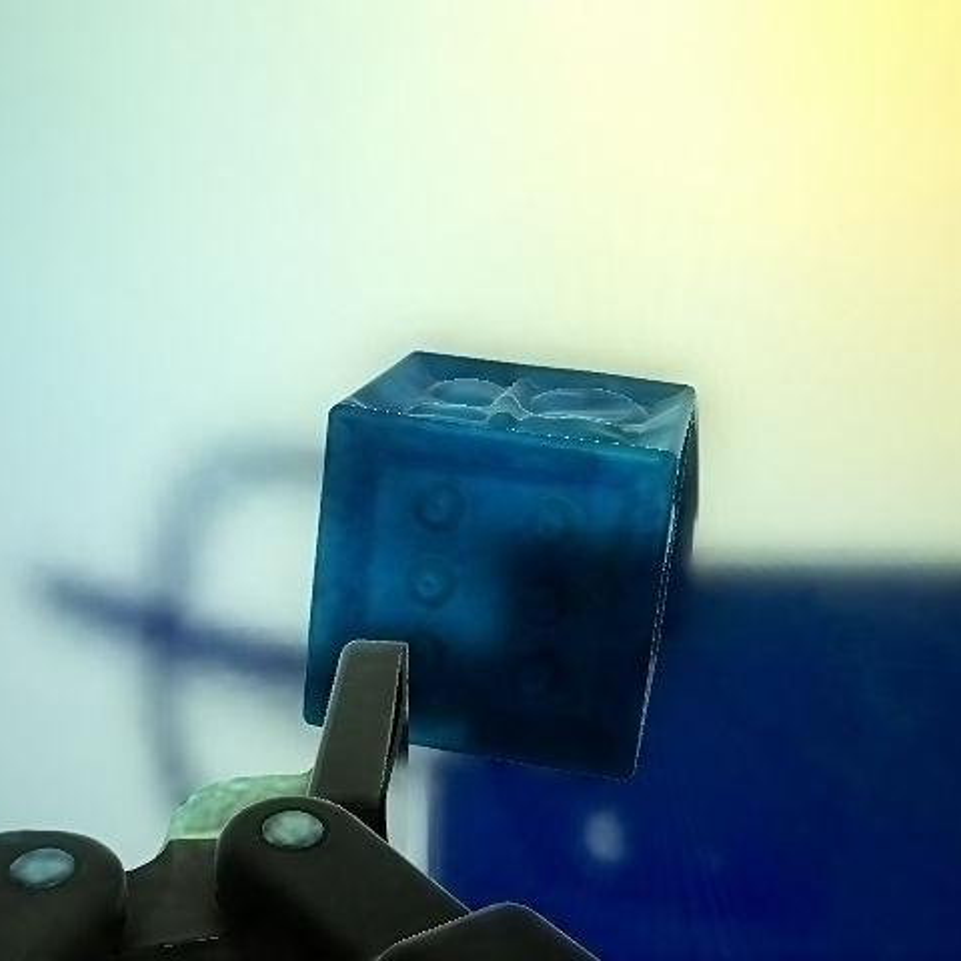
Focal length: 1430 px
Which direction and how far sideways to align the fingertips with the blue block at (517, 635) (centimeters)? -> left: 3
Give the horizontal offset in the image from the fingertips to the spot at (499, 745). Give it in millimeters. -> left: 30
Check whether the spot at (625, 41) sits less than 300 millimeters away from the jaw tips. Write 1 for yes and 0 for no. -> 1
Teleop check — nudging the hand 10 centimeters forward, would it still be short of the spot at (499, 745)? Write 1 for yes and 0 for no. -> 0
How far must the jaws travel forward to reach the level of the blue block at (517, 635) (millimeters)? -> 54
